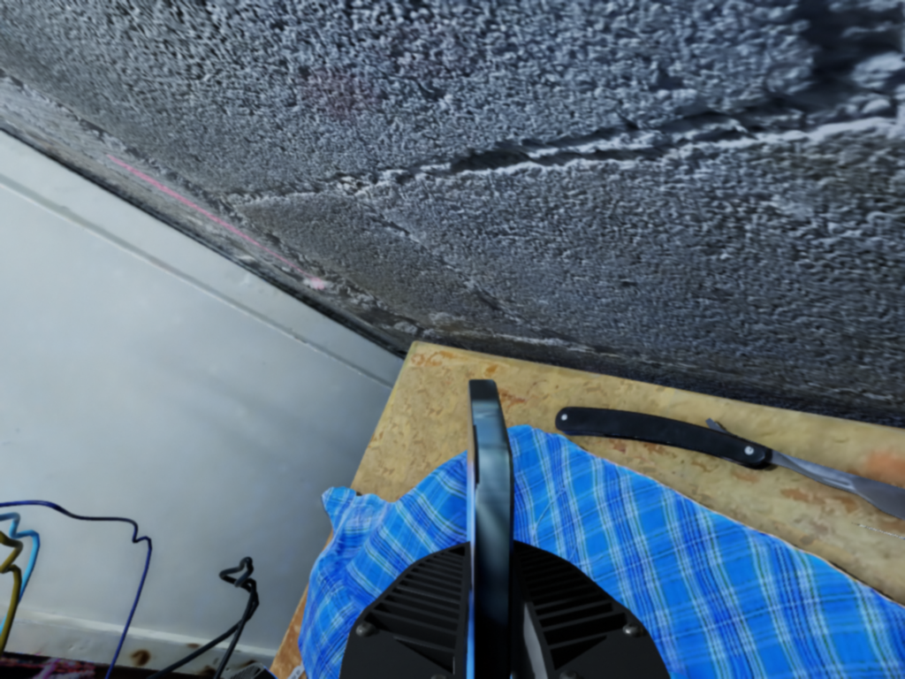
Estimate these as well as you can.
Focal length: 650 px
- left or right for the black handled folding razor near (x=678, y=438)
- right
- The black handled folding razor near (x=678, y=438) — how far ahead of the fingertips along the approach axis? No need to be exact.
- about 20 cm
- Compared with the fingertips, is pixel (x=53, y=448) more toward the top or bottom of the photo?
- top
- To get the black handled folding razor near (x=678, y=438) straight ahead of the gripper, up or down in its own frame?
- down
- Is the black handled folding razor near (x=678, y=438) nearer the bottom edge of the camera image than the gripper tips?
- no
